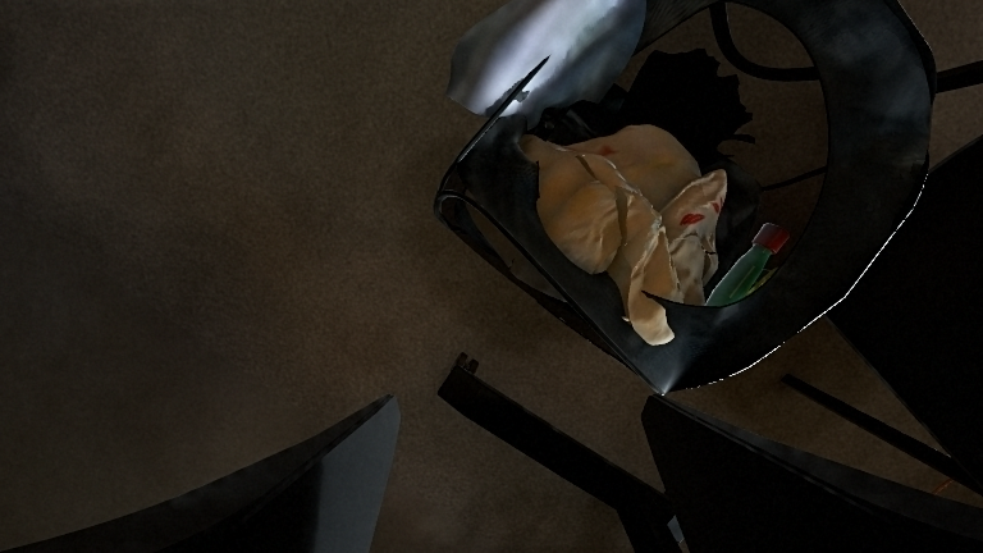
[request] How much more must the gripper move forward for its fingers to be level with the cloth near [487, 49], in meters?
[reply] 0.275 m
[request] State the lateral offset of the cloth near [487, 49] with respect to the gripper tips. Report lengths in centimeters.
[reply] left 1.2 cm
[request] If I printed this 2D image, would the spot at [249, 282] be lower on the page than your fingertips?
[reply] no
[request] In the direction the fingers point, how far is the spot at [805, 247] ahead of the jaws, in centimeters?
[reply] 20.3 cm
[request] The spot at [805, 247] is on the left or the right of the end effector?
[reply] right
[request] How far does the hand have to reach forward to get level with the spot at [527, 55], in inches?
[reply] 10.9 in
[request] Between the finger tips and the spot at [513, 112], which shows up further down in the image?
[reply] the finger tips
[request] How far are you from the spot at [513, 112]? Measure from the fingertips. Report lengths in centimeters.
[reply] 30.4 cm
